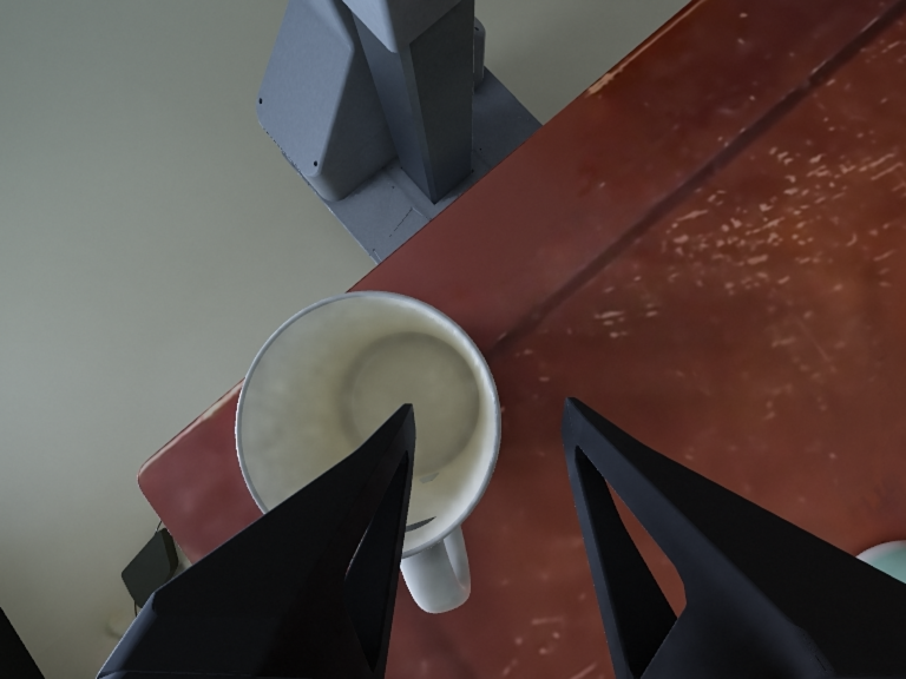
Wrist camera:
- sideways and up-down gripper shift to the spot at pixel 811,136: Right 0.20 m / up 0.08 m.
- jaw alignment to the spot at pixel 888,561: Right 0.21 m / down 0.11 m.
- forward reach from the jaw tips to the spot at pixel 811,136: 0.17 m.
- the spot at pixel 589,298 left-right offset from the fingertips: Right 0.07 m.
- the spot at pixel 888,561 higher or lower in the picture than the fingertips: Lower.
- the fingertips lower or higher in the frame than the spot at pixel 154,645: Higher.
